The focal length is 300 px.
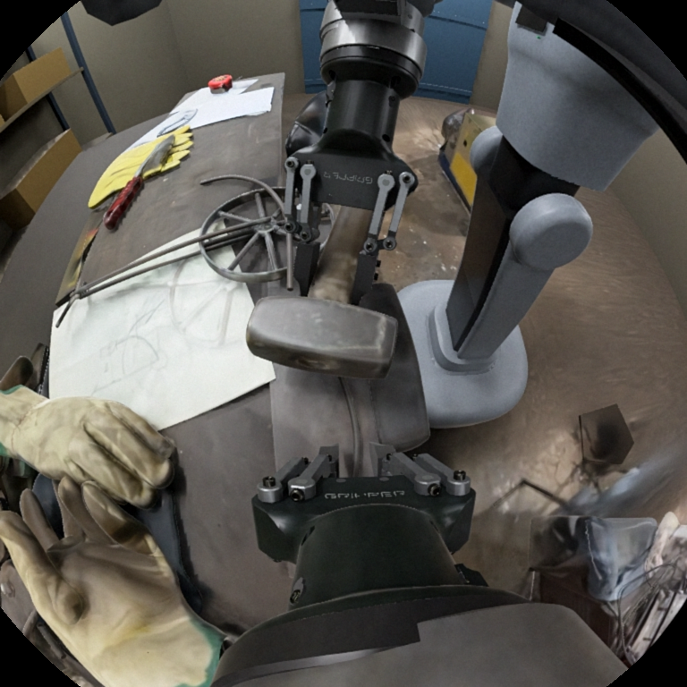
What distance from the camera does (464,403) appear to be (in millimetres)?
894

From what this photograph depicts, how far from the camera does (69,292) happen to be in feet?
1.020

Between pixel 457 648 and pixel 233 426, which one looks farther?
pixel 233 426

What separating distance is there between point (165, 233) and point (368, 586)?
17.08 inches

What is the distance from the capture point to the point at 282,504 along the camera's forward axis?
0.337 ft

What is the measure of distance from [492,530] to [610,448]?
2.585ft

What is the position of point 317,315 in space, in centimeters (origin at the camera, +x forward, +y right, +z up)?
(19.5, -1.7, 1.9)

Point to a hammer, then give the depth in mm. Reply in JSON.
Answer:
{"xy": [337, 324], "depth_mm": 192}

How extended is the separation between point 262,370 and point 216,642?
220 mm

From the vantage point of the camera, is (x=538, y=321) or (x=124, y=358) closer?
(x=124, y=358)

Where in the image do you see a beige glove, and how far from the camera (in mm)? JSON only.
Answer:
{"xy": [116, 587], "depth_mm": 108}

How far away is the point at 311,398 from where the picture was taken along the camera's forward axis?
24.8cm

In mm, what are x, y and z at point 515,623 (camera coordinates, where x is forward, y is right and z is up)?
(22, 22, -37)

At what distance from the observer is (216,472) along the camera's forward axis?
223 mm

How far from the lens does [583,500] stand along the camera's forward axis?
93.5cm

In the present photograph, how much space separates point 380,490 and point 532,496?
1.304m

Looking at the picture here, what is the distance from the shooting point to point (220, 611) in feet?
0.554

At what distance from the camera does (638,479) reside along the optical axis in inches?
36.74

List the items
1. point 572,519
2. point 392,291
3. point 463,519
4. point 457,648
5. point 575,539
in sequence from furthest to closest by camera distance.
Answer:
point 572,519 → point 575,539 → point 392,291 → point 463,519 → point 457,648

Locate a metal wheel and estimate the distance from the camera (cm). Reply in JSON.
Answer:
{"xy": [264, 224], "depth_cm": 31.0}
